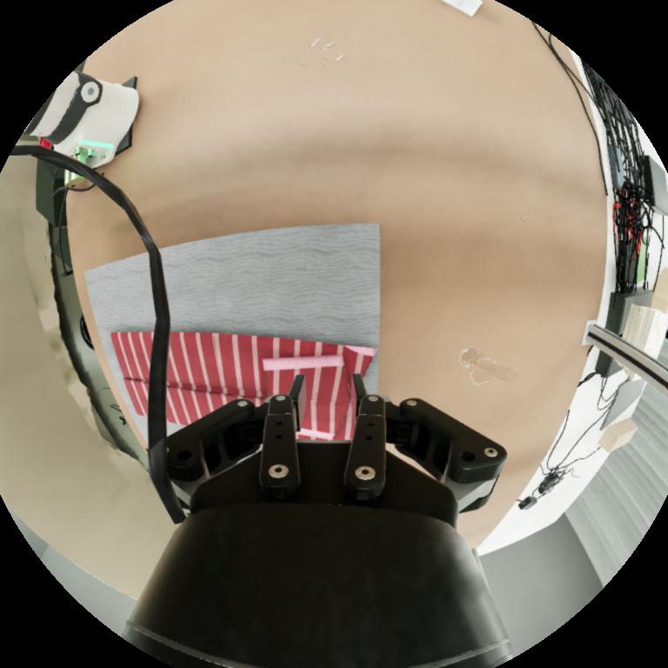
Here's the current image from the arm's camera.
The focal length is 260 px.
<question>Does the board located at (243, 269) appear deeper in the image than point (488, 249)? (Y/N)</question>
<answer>N</answer>
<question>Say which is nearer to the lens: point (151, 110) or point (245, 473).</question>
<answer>point (245, 473)</answer>
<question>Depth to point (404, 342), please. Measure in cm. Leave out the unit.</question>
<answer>39.7</answer>
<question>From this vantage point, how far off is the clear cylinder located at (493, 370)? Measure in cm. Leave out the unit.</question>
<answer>30.0</answer>
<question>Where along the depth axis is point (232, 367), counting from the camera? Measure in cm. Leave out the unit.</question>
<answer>31.9</answer>
